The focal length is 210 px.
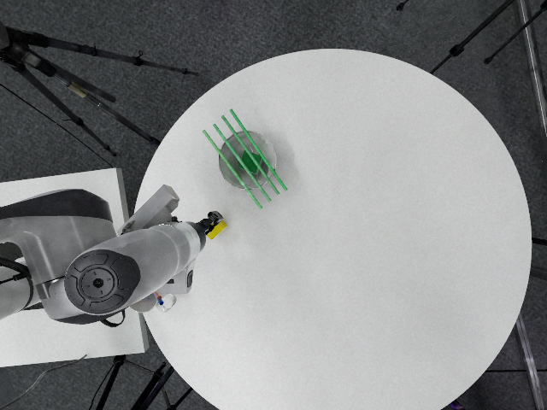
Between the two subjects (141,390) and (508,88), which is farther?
(141,390)

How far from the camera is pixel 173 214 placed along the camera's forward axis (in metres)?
0.647

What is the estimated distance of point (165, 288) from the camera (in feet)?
1.240

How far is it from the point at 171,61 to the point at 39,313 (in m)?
1.425

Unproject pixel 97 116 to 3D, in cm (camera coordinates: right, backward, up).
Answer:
(-114.2, -137.7, 57.2)

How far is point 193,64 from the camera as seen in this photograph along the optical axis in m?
1.345

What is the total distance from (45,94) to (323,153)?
903mm

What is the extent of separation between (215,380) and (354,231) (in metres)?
0.634

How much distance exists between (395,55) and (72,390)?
3081mm

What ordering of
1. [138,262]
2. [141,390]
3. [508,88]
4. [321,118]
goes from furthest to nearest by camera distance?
[141,390] → [508,88] → [321,118] → [138,262]

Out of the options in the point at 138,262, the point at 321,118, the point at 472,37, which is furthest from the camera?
the point at 472,37

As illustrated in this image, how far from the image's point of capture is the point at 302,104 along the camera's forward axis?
0.621 meters

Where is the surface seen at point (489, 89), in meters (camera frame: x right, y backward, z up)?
(1.323, -1.305, 0.710)

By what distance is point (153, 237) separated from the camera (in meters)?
0.284

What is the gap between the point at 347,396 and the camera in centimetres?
66.0

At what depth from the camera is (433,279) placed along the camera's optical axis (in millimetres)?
636

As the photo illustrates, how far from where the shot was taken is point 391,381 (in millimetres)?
654

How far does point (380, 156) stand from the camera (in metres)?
0.623

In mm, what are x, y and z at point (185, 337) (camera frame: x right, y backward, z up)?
(-274, -665, -415)

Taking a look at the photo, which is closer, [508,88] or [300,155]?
[300,155]

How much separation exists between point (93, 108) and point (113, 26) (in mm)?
534

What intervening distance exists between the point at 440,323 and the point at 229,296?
0.643m

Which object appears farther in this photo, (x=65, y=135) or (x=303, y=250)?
(x=65, y=135)
